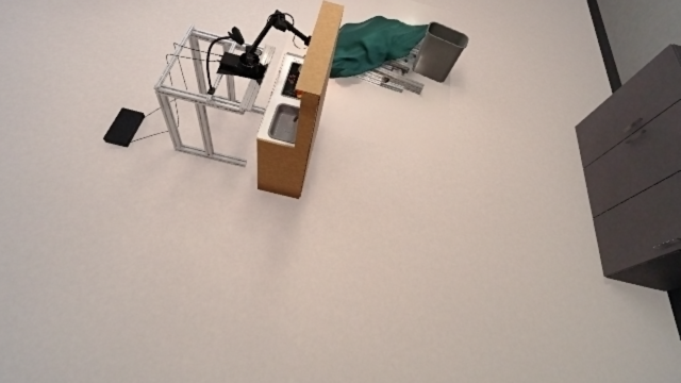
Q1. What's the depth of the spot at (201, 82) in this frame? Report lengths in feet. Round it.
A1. 8 feet.

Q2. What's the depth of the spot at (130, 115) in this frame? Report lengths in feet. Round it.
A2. 8 feet.

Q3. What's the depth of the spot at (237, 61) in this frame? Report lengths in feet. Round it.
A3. 7 feet.

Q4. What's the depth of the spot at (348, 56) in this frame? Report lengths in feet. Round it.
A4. 10 feet.

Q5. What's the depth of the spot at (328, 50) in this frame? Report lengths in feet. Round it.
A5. 6 feet.

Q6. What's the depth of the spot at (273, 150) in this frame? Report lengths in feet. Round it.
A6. 6 feet.

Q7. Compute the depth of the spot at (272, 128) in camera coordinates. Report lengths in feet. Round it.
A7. 7 feet.

